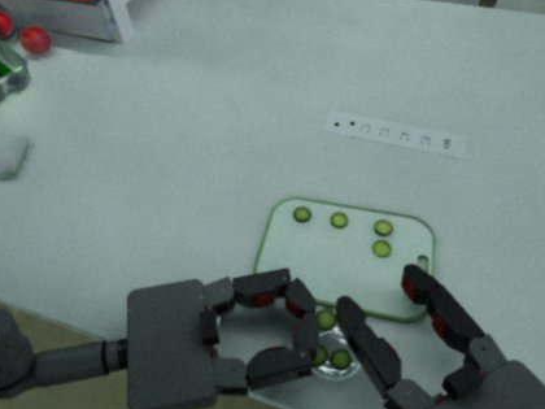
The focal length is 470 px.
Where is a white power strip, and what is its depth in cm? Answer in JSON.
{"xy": [382, 129], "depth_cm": 100.4}
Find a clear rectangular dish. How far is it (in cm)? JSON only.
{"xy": [16, 64], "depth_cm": 119.0}
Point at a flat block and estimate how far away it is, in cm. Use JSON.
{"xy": [3, 156], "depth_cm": 99.0}
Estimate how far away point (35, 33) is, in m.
1.22
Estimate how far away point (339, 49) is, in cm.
119.5
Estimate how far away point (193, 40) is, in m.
1.26
